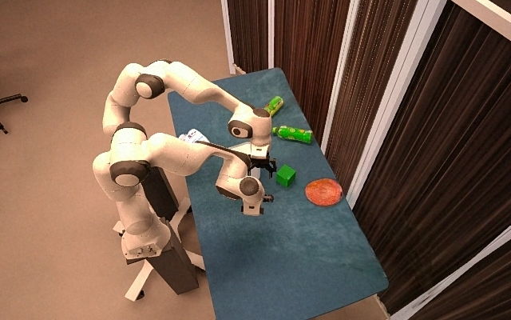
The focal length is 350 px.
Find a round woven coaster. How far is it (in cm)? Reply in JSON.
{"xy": [324, 192], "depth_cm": 173.7}
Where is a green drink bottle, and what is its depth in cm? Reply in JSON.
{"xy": [287, 132], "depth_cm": 189.5}
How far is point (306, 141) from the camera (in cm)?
189.1
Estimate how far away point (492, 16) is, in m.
0.798
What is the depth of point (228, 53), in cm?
310.1
